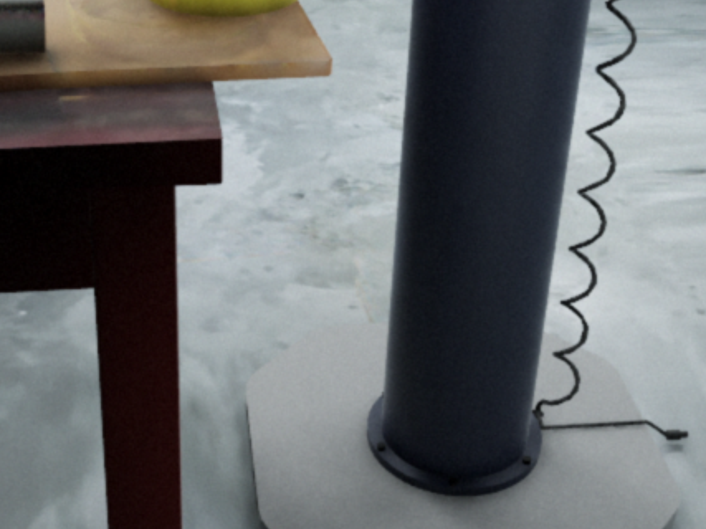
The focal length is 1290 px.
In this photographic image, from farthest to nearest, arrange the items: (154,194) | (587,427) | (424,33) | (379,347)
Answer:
1. (379,347)
2. (587,427)
3. (424,33)
4. (154,194)

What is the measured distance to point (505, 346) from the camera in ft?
4.672

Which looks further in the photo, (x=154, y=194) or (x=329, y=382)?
(x=329, y=382)

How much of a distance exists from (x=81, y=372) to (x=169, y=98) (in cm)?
103.2

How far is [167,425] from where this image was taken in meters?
0.837

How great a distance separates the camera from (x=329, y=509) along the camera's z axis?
4.850ft

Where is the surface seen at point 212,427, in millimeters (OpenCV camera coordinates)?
(-177, 204, 1637)

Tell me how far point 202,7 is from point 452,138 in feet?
1.666

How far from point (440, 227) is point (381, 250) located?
2.188 ft

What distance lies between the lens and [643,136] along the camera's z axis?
2.405 metres

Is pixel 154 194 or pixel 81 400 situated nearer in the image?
pixel 154 194

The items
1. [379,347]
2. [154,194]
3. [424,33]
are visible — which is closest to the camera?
[154,194]

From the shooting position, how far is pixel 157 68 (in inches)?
29.80

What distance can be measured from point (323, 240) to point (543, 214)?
72.3 centimetres

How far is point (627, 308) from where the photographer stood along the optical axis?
1.912 metres

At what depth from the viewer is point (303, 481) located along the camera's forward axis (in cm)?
151.6

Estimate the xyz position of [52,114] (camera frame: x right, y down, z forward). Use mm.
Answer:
(-169, -84, 720)

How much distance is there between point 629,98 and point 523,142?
1.332 metres

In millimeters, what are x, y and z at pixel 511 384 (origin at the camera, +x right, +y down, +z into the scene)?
(178, 134, 1461)

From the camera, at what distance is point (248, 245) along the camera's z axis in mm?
2009

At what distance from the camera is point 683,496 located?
61.90 inches

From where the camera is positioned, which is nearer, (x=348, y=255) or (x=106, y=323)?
(x=106, y=323)

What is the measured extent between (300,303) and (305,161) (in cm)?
44.3
